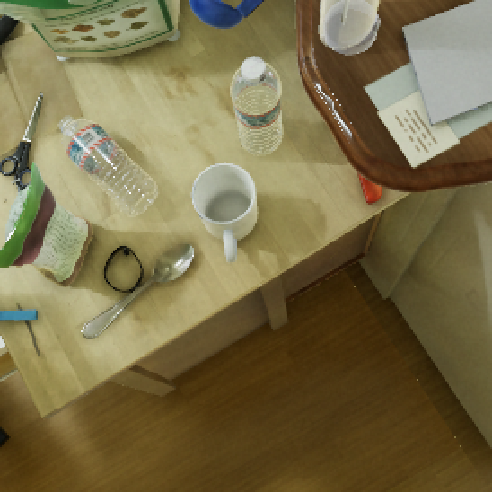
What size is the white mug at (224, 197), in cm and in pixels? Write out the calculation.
Physical size ≈ 10.5 cm
Edge pixels: (206, 168), (248, 233)
Size in pixels = √((248 - 206)² + (233 - 168)²) = 77 px
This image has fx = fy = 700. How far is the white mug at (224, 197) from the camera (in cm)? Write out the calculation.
Depth = focal length · physical size / size in pixels = 700 · 10.5 / 77 = 95.5 cm
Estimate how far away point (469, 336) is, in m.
1.380
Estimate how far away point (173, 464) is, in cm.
180.3
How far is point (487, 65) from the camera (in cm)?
80.8
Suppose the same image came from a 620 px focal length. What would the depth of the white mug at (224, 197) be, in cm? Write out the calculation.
Depth = focal length · physical size / size in pixels = 620 · 10.5 / 77 = 84.5 cm
